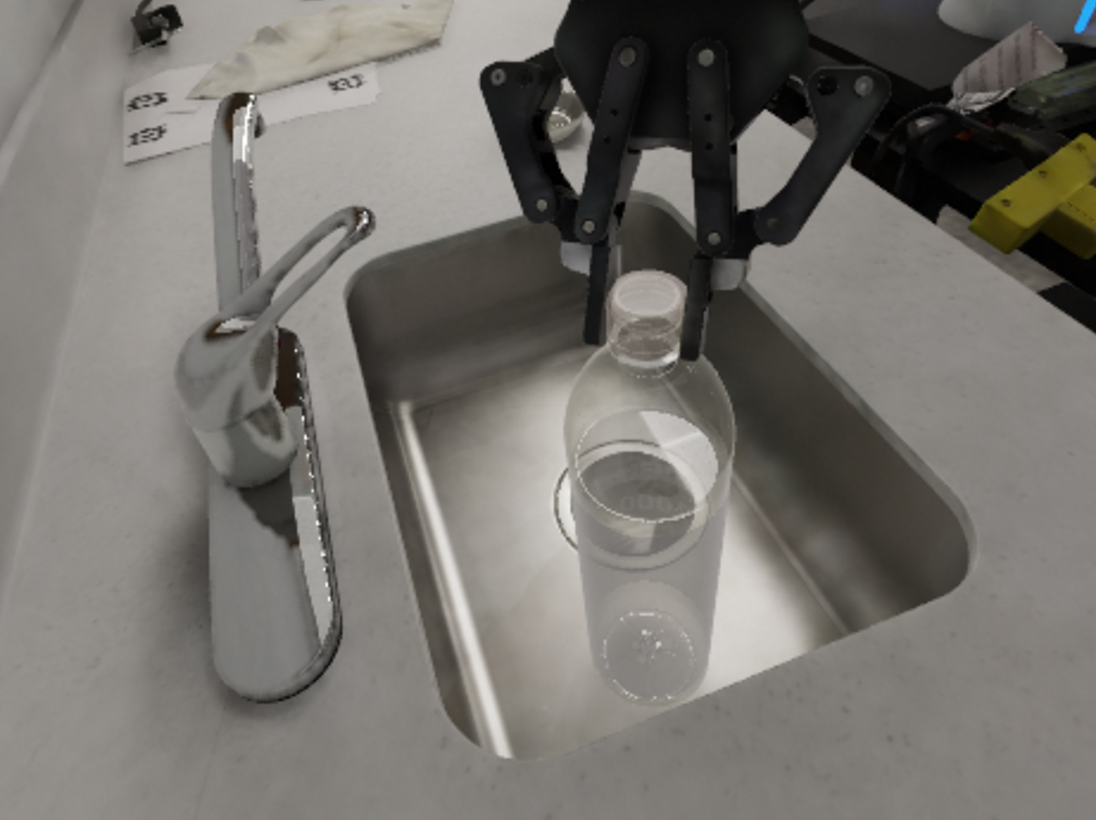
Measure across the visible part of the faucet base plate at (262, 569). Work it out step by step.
Real size ~ 6.1 cm
Opposite edges: (209, 518), (328, 513)
Apparent size = sqrt((328 - 209)**2 + (518 - 513)**2) = 119 px
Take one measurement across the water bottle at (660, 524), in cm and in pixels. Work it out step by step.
Real size ~ 6.6 cm
Opposite edges: (575, 524), (724, 524)
Apparent size = 724 - 575 = 149 px
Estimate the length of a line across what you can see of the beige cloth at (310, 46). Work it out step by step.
Real size ~ 33.4 cm
Opposite edges: (204, 77), (451, 6)
Apparent size = sqrt((451 - 204)**2 + (77 - 6)**2) = 257 px
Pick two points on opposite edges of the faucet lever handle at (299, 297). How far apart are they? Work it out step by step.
Real size ~ 13.3 cm
Opposite edges: (183, 414), (375, 222)
Apparent size = sqrt((375 - 183)**2 + (414 - 222)**2) = 272 px
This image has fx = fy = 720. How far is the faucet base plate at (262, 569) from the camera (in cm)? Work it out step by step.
Depth = focal length * real size / apparent size = 720 * 6.1 / 119 = 36.9 cm
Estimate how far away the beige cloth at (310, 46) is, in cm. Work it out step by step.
Depth = focal length * real size / apparent size = 720 * 33.4 / 257 = 93.6 cm
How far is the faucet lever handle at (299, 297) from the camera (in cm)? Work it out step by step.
Depth = focal length * real size / apparent size = 720 * 13.3 / 272 = 35.2 cm
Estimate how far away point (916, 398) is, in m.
0.402
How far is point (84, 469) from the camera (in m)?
0.433
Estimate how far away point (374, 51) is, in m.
0.878
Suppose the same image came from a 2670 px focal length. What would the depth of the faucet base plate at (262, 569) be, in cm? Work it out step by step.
Depth = focal length * real size / apparent size = 2670 * 6.1 / 119 = 136.9 cm
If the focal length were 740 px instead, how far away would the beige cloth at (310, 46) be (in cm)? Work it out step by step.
Depth = focal length * real size / apparent size = 740 * 33.4 / 257 = 96.2 cm
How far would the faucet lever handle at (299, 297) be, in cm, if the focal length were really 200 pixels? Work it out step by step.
Depth = focal length * real size / apparent size = 200 * 13.3 / 272 = 9.8 cm
